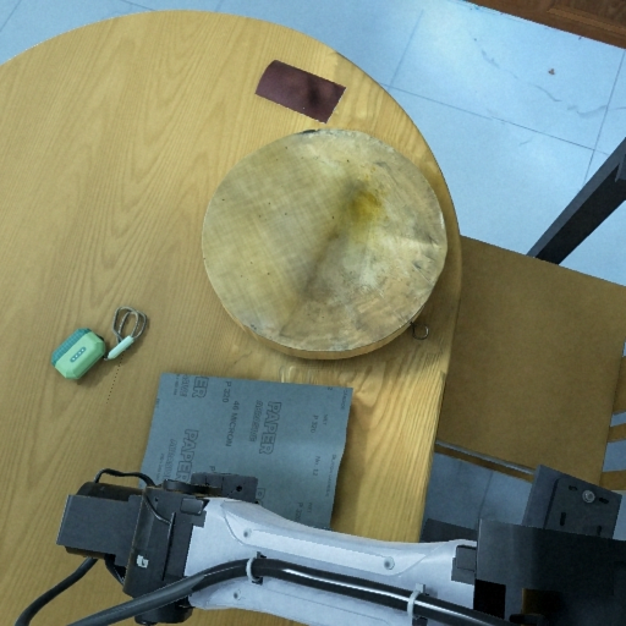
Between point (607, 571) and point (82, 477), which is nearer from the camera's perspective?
point (607, 571)

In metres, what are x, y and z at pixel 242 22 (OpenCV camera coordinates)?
(-0.106, -0.438, 0.895)

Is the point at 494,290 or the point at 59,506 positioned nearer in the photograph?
the point at 59,506

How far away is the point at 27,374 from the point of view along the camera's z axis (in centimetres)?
74.4

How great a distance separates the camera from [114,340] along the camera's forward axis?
75.5 centimetres

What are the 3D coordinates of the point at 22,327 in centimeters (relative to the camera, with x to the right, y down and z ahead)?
(-37.3, 1.8, 76.2)

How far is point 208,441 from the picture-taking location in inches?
27.59

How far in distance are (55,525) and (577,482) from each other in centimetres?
60.1

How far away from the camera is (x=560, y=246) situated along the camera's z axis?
117.0 centimetres

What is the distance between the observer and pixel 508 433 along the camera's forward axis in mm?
1035

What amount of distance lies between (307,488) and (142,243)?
1.262ft

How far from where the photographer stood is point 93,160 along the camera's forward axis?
831 millimetres

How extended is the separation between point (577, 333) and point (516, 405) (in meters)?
0.18

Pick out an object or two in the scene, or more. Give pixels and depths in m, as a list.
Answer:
- round wooden cutting board (352, 272): 0.727 m

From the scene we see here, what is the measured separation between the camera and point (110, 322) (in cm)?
76.2

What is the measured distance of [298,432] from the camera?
700 millimetres

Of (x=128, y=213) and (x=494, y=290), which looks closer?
(x=128, y=213)

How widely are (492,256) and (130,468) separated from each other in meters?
0.76
